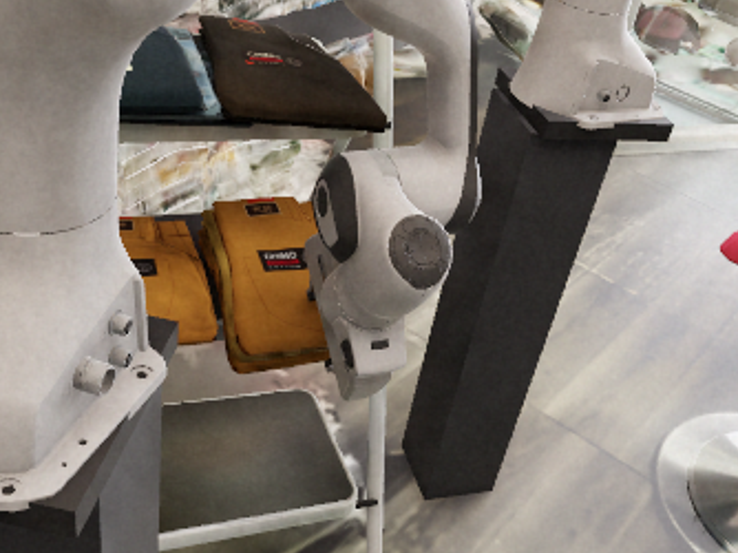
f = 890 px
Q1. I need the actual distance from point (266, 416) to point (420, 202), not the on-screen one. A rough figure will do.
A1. The actual distance between point (266, 416) and point (420, 202) is close to 63 cm.

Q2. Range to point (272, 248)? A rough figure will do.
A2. The photo places point (272, 248) at a depth of 118 cm.

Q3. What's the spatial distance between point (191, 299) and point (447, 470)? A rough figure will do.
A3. The distance from point (191, 299) to point (447, 470) is 66 cm.

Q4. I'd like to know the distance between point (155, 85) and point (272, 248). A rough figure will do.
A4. In the real scene, point (155, 85) and point (272, 248) are separated by 27 cm, point to point.

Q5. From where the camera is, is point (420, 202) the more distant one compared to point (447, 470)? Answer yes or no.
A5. No

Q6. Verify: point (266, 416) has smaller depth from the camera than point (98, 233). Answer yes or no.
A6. No

